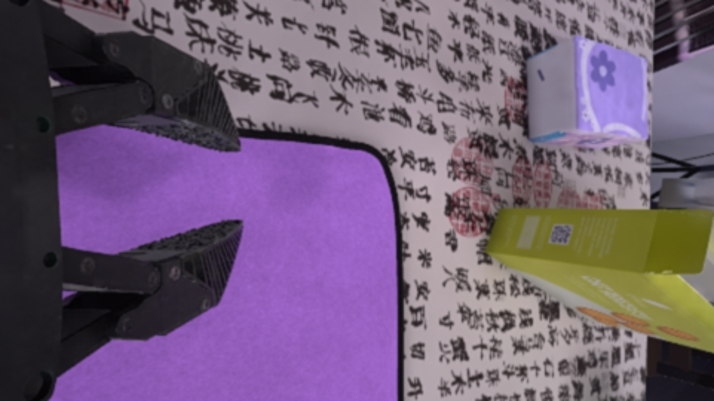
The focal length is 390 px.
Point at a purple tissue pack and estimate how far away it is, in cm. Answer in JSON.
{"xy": [584, 91], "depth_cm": 37.7}
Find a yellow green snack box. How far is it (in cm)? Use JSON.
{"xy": [661, 269], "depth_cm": 25.7}
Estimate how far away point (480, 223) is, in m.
0.39
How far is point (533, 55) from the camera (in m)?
0.42
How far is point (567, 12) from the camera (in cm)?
46.9
